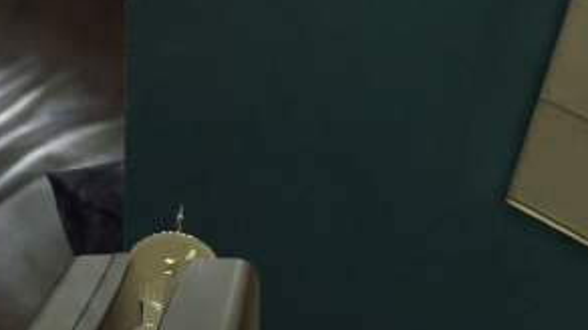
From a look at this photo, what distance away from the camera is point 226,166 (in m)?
0.400

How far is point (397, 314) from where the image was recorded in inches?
15.21

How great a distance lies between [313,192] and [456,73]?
0.083 m

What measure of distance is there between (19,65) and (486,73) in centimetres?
123.7

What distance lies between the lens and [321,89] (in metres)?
0.353

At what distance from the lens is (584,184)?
0.959 ft

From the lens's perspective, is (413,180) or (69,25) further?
(69,25)

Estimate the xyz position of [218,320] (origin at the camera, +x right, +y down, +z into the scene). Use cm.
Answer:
(-0.6, 1.2, 8.2)

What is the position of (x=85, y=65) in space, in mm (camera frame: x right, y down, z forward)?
(-289, -138, 1489)

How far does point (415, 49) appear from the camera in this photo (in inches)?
12.68

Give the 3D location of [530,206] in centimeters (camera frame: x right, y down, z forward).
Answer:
(6.8, 1.2, 30.8)

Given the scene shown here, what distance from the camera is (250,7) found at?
353 millimetres

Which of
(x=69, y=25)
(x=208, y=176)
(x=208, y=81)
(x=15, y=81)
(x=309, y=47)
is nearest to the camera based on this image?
(x=309, y=47)

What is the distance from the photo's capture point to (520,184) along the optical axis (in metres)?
0.306

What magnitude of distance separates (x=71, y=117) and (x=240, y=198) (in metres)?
1.023

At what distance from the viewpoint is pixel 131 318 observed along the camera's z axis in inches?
3.74

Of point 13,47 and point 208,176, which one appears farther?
point 13,47

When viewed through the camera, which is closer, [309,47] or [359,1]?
[359,1]

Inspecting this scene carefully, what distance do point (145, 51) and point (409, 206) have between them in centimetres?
11.4

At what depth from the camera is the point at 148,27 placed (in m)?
0.386

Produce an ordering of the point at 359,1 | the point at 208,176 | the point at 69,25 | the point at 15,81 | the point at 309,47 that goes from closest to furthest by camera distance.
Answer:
the point at 359,1, the point at 309,47, the point at 208,176, the point at 15,81, the point at 69,25

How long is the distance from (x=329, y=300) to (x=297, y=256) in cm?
2.1

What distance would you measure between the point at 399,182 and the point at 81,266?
264 millimetres
